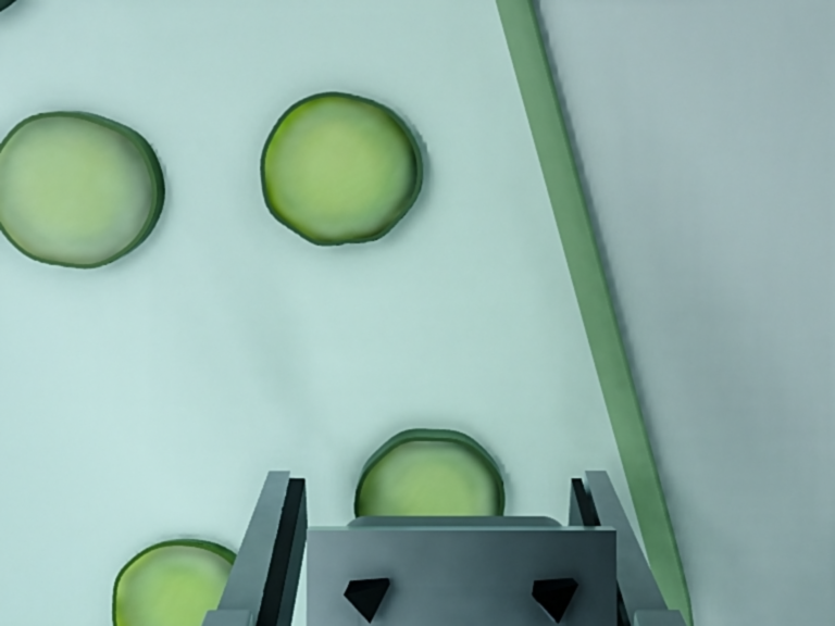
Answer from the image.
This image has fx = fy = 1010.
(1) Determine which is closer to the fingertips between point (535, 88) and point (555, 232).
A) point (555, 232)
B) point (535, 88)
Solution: A
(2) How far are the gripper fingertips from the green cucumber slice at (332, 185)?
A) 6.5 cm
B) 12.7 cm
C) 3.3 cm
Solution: A
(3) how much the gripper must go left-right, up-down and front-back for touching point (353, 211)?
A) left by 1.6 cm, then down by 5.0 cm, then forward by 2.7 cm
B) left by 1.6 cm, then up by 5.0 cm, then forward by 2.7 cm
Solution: B
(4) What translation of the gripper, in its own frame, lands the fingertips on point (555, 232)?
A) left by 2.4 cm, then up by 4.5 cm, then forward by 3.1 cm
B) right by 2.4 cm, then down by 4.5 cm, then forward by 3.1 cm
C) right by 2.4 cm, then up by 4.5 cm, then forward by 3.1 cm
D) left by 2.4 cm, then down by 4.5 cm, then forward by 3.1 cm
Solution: C
